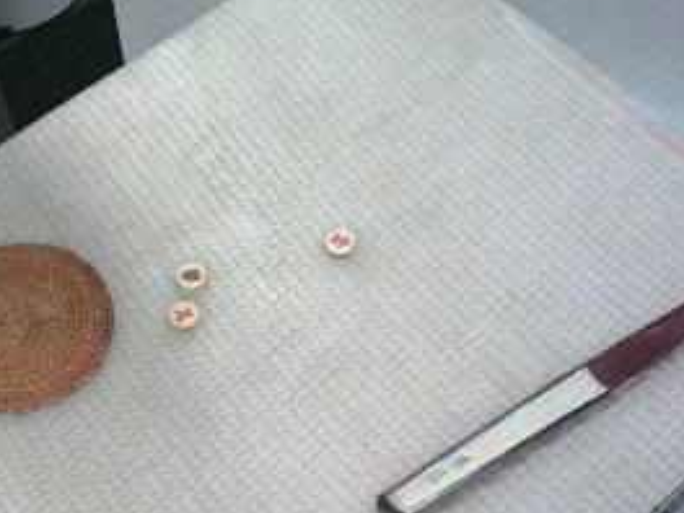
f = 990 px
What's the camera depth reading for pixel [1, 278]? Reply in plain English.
Depth: 804 mm.
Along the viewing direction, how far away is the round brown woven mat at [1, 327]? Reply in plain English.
Roughly 781 mm from the viewpoint.
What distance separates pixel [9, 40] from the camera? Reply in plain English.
The camera is 946 mm from pixel [9, 40].
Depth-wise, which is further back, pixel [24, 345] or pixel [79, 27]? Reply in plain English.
Pixel [79, 27] sits farther back.
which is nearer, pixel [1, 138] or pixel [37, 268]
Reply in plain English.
The nearer one is pixel [37, 268].
